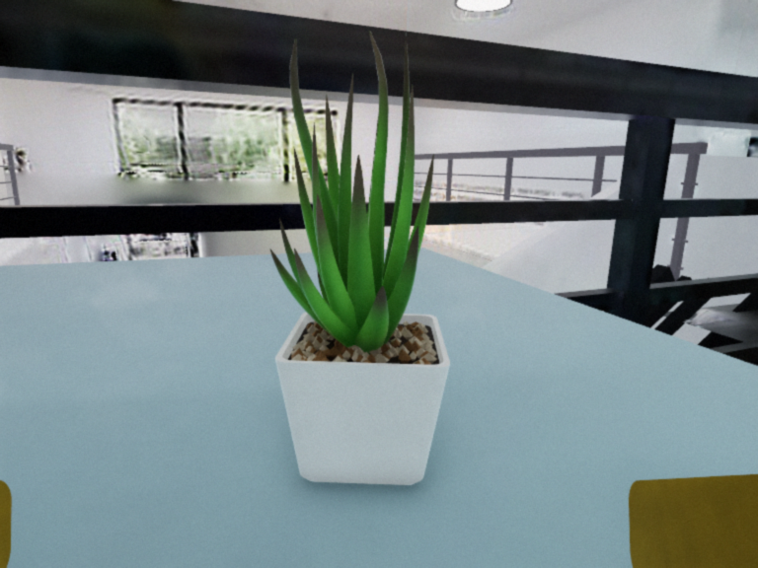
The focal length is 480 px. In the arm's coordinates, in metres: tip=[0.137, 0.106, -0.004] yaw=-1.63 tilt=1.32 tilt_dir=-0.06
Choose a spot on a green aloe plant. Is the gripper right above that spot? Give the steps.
Green aloe plant: pixel (336, 353)
Going straight down, the gripper lands: below the image
Offset right in the image ≈ -0.004 m
Offset up in the image ≈ 0.075 m
Image right, in the arm's axes = (cos(yaw), sin(yaw)) = (cos(-1.63), sin(-1.63)) = (-0.059, -0.998)
Image up, in the arm's axes = (-sin(yaw), cos(yaw)) = (0.998, -0.059)
Move = offset right × image right + offset up × image up = -0.004 × (-0.059, -0.998) + 0.075 × (0.998, -0.059) = (0.075, 0.000) m
New position = tip + move = (0.137, 0.106) + (0.075, 0.000) = (0.212, 0.106) m
Distance to move = √(0.075² + 0.000²) = 0.075 m
Lined up (within 0.02 m)? 0.075 ≥ 0.02, so no
